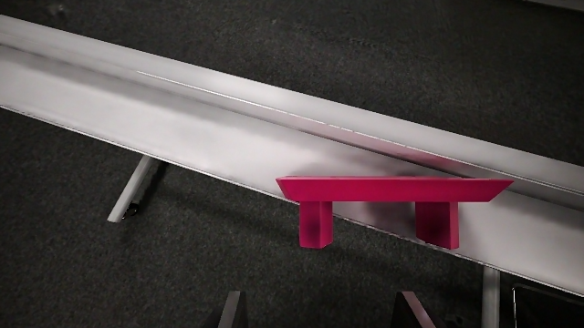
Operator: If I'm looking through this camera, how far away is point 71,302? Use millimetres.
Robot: 745
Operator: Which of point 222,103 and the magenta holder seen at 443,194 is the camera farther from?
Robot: point 222,103
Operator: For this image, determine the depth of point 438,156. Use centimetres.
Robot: 17.6
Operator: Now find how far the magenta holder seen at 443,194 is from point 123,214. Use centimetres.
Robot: 96.0
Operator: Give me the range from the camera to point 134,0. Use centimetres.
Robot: 122.1
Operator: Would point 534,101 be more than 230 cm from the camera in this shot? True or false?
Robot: false
